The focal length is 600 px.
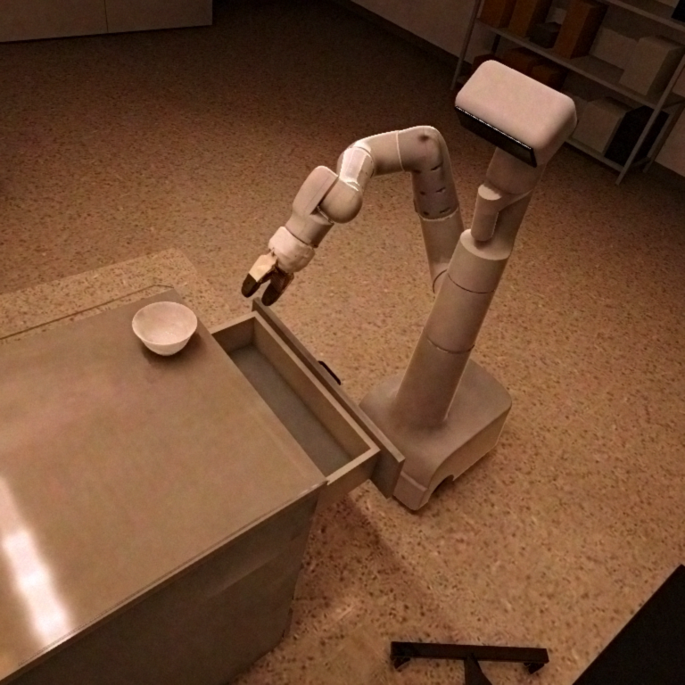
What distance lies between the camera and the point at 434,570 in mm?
1910

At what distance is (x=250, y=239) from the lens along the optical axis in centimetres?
300.4

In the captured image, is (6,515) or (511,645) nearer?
(6,515)

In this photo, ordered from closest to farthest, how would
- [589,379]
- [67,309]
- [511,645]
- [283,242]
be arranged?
[283,242] → [511,645] → [67,309] → [589,379]

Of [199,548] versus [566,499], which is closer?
[199,548]

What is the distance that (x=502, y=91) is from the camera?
1.18 m

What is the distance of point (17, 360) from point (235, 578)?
58.9cm

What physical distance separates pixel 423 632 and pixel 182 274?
180.4 cm

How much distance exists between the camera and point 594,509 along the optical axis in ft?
7.15

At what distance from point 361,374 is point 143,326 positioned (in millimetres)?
1358

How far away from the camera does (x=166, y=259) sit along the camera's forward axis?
2.79 metres

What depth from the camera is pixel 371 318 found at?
2.73 metres

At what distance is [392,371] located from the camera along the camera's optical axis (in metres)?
2.51

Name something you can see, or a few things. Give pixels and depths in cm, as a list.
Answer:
- white bowl (179, 323): 124.7 cm

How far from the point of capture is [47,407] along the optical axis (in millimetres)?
1087

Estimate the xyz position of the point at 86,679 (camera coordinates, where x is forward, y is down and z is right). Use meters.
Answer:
(0.977, 0.553, -0.419)

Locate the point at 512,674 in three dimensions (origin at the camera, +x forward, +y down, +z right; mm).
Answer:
(1722, 961, 491)

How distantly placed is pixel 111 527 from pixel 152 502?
7.1cm
